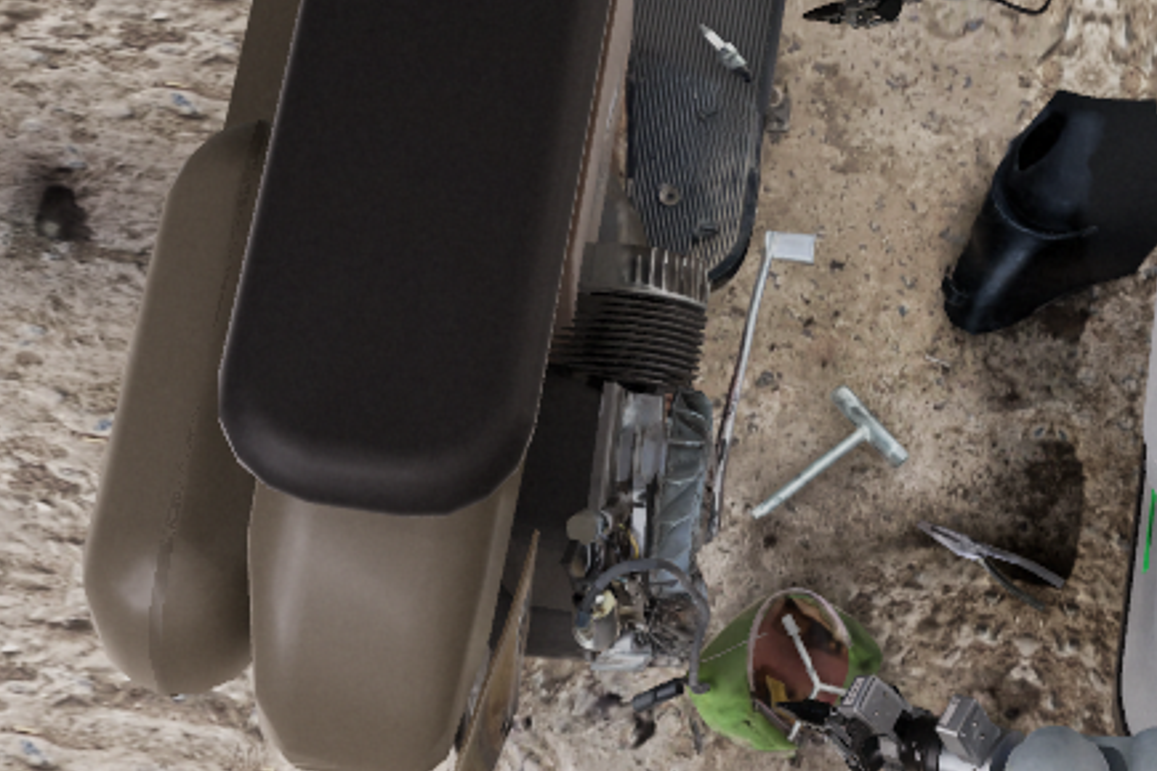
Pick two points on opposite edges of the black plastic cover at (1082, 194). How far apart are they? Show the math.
Physical size ~ 27.3 cm
Endpoints: (1023, 318), (1130, 98)
Size in the image = sqrt((1130 - 1023)**2 + (318 - 98)**2) = 245 px
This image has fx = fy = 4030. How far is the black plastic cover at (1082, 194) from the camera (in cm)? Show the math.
Distance from the camera = focal length * physical size / size in the image = 4030 * 27.3 / 245 = 449.1 cm
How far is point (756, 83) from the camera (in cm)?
423.2
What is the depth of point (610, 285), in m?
3.931
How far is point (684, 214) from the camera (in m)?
4.169
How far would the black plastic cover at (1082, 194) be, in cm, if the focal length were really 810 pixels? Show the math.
Distance from the camera = focal length * physical size / size in the image = 810 * 27.3 / 245 = 90.3 cm
